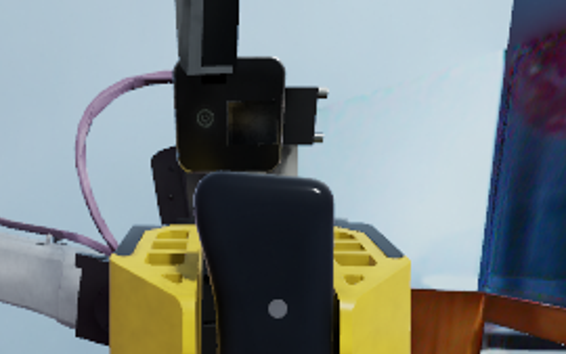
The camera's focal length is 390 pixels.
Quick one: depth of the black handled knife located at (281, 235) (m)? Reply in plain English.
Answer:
The camera depth at the black handled knife located at (281, 235) is 0.09 metres.
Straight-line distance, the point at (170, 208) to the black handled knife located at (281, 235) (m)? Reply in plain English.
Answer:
The point at (170, 208) and the black handled knife located at (281, 235) are 0.18 metres apart.
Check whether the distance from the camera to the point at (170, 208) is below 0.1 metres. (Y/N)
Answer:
N.
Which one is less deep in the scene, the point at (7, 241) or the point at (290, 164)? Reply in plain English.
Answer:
In the depth comparison of the point at (7, 241) and the point at (290, 164), the closer one is the point at (290, 164).
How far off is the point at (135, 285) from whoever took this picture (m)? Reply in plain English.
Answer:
In camera coordinates, the point at (135, 285) has a depth of 0.09 metres.
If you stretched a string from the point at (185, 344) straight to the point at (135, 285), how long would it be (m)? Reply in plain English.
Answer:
Taking depth into account, the point at (185, 344) and the point at (135, 285) are 0.02 metres apart.
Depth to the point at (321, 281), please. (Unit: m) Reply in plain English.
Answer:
The range from the camera to the point at (321, 281) is 0.08 metres.
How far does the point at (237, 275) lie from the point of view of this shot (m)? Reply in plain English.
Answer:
The point at (237, 275) sits 0.08 metres from the camera.
